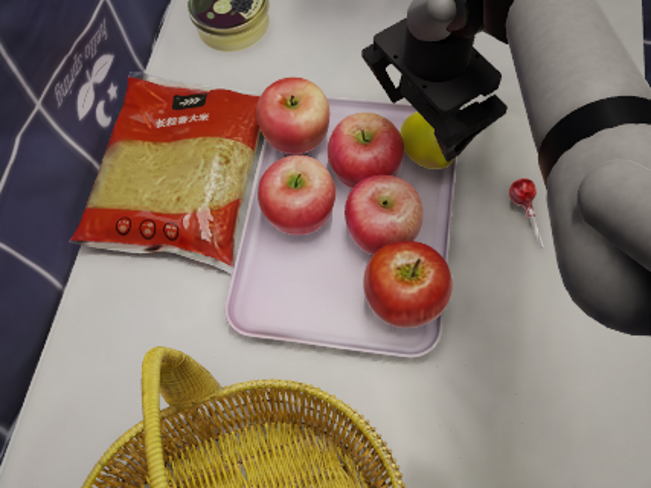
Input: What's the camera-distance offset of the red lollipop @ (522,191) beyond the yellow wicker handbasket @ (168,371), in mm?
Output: 212 mm
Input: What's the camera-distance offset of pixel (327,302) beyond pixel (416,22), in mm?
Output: 184 mm
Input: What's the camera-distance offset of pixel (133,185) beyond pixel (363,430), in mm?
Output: 180 mm
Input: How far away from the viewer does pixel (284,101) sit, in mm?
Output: 740 mm
